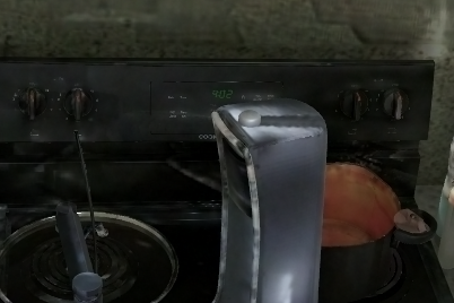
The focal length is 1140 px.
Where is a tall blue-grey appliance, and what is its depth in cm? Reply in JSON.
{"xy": [274, 226], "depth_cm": 160.3}
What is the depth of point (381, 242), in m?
1.824
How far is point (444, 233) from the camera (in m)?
2.033
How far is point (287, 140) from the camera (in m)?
1.531
